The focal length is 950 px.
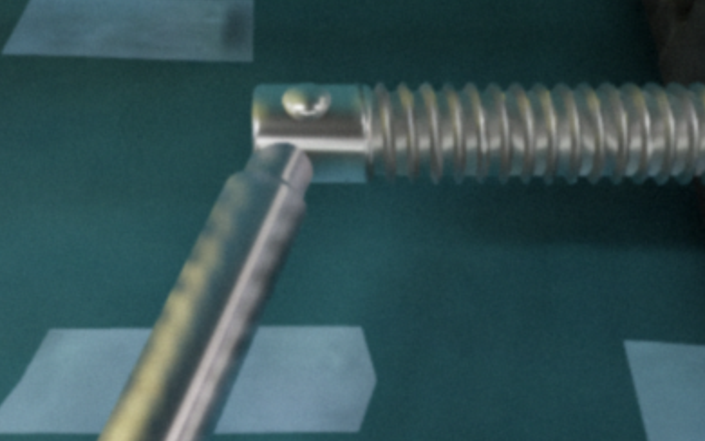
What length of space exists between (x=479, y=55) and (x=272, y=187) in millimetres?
88

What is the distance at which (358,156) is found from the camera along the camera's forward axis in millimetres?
120

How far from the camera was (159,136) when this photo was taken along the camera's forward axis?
17.5 centimetres

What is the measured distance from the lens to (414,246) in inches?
6.45

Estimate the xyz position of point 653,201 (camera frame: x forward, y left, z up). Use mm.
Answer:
(171, -54, 3)

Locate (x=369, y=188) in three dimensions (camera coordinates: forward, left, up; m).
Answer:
(0.170, -0.003, 0.006)

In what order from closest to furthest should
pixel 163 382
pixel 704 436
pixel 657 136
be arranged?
pixel 163 382 → pixel 657 136 → pixel 704 436

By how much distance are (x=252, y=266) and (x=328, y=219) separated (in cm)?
5.8

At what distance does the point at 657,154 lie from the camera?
12.3 cm

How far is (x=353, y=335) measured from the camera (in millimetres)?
154

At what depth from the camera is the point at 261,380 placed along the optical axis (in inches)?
5.86

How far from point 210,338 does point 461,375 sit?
0.194 ft

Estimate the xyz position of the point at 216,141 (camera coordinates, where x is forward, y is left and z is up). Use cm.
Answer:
(17.5, 2.5, 1.5)

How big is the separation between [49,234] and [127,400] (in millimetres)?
72

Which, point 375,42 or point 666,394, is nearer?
point 666,394

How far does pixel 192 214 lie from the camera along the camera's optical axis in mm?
166

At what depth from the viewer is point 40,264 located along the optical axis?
0.159 m

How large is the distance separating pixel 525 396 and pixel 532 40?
78 millimetres

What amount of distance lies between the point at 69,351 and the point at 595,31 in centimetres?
12.0

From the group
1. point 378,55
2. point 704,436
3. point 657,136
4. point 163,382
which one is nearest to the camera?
point 163,382

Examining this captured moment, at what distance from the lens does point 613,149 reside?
122 millimetres

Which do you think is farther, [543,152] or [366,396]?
[366,396]

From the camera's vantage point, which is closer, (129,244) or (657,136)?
(657,136)
